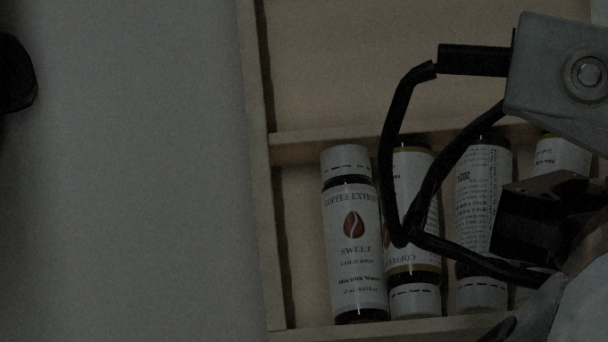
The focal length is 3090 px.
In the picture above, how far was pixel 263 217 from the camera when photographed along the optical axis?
1.287m

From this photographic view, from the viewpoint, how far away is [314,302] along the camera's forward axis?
130.2 centimetres

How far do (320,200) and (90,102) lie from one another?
110mm

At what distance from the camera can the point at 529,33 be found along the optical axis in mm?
1100

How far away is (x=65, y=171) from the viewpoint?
1.325m

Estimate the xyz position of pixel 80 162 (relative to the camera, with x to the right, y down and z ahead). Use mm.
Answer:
(-96, -4, 1326)

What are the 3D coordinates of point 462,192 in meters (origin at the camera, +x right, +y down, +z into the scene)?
(0.067, 0.009, 1.296)

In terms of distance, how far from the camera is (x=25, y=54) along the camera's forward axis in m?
1.338

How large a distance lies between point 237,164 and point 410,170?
0.260 ft

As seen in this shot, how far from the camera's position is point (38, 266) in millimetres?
1310

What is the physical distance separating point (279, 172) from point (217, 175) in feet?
0.088

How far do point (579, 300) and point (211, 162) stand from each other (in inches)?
12.03

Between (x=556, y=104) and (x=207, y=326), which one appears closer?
(x=556, y=104)

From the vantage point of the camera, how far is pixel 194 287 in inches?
51.42

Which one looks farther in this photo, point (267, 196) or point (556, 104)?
point (267, 196)

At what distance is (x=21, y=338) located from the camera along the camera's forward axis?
1299mm
